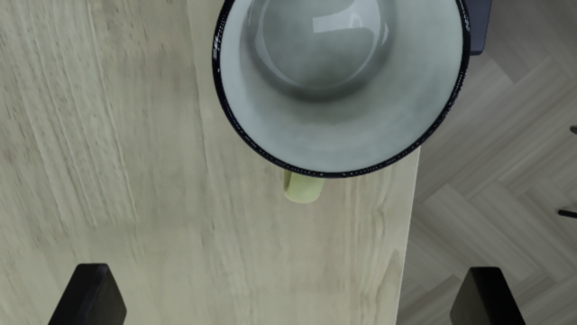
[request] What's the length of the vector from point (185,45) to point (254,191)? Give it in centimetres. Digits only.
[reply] 10.3
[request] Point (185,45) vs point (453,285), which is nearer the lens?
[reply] point (185,45)
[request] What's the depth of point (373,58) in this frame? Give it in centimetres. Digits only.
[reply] 23.2
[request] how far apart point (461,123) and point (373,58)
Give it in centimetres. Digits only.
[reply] 88.0
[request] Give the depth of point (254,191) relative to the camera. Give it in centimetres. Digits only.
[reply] 28.2
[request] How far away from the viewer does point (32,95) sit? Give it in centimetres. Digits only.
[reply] 24.5
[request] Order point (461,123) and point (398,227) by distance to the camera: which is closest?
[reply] point (398,227)
